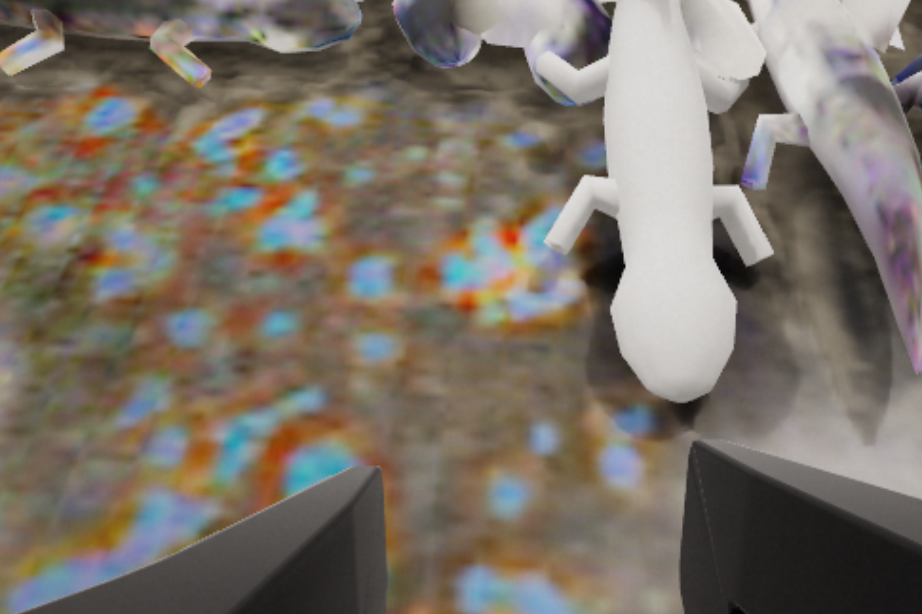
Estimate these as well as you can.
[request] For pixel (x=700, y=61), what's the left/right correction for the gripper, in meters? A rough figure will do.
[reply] Maybe 0.03 meters right.
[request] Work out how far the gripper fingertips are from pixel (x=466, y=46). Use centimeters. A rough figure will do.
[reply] Something like 8 centimeters.
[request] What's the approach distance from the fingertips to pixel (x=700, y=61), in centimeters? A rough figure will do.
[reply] 7 centimeters in the pointing direction.
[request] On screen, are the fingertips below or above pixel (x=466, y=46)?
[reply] In the picture, the fingertips are below pixel (x=466, y=46).
